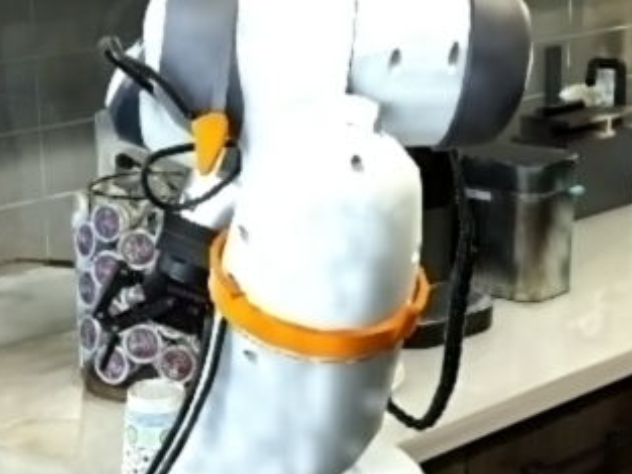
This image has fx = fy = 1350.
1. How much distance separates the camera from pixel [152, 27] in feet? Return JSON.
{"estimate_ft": 2.4}
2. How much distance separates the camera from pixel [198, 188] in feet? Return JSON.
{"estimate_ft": 4.0}
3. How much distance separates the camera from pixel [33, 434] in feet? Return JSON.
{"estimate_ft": 5.3}
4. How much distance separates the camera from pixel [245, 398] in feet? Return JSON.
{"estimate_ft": 2.5}
